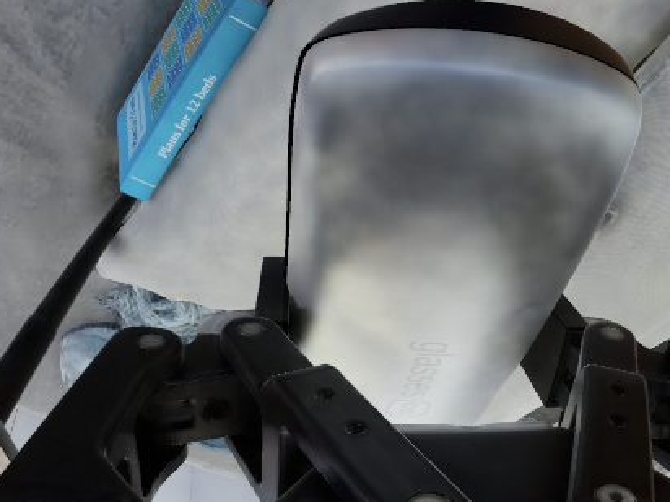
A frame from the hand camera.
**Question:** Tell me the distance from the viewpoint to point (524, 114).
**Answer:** 0.09 meters

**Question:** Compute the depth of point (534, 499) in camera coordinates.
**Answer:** 0.08 meters

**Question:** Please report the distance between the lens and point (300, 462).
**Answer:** 0.10 meters

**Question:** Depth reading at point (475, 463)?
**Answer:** 0.09 meters

